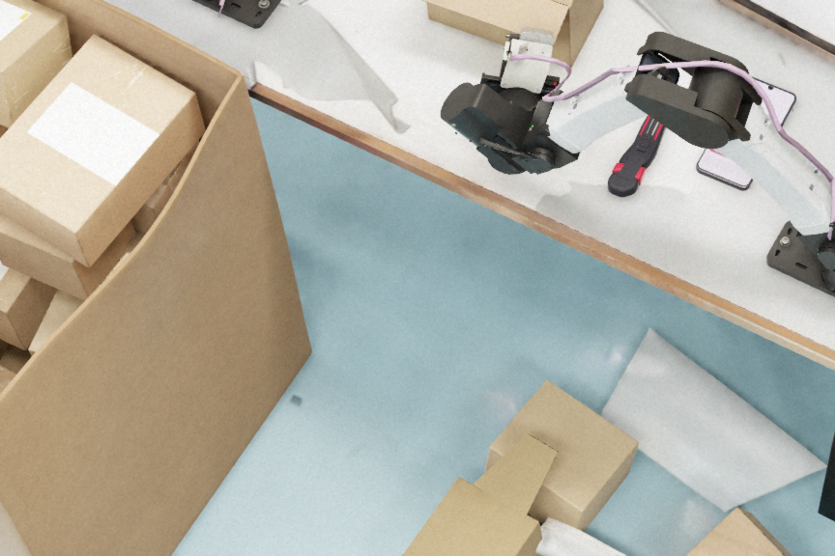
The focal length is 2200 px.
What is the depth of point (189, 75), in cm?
296.2
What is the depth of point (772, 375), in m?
3.516
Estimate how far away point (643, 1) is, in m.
2.980
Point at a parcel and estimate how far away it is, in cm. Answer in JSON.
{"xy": [132, 119], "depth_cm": 295.2}
